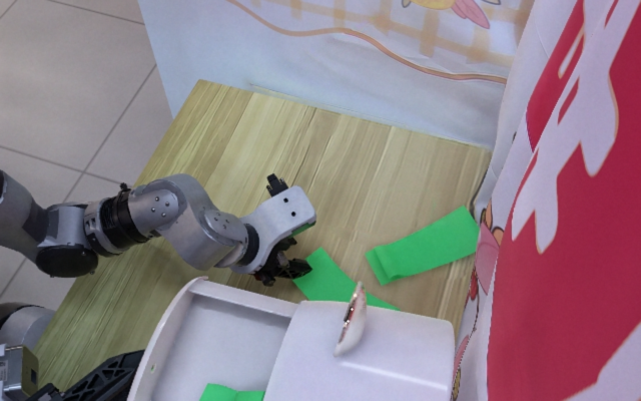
Question: Before I do anything, I need to know how wide the green strip at (x=456, y=235) is.
Answer: 56 millimetres

Question: From the image, estimate how long the green strip at (x=456, y=235) really is.
Answer: 159 millimetres

